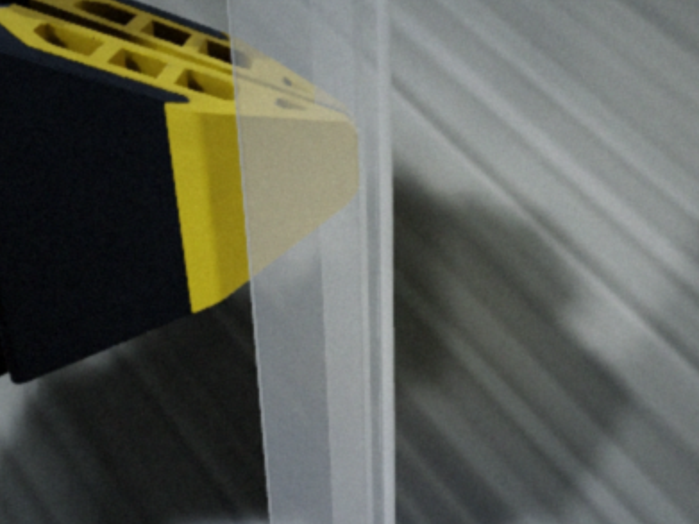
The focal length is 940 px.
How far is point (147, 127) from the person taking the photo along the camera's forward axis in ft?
0.477

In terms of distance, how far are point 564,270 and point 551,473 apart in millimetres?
69

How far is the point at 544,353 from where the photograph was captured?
310mm

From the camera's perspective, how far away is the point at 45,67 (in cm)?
14.1

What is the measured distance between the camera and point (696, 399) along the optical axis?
11.52 inches

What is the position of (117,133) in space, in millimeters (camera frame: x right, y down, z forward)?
(-35, -20, 145)

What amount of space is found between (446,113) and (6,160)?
23.2 centimetres

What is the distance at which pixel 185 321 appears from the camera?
0.348 metres

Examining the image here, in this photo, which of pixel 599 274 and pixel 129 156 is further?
pixel 599 274

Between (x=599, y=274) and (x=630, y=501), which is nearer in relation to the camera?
(x=630, y=501)

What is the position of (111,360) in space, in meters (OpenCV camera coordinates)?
(-0.087, 0.036, 0.348)

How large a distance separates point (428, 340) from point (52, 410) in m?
0.139

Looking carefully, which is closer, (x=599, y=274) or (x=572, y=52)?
(x=599, y=274)

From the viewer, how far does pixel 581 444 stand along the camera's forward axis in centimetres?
29.6

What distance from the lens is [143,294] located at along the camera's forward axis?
0.157 metres

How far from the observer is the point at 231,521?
0.313m

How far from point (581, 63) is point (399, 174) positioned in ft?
0.263
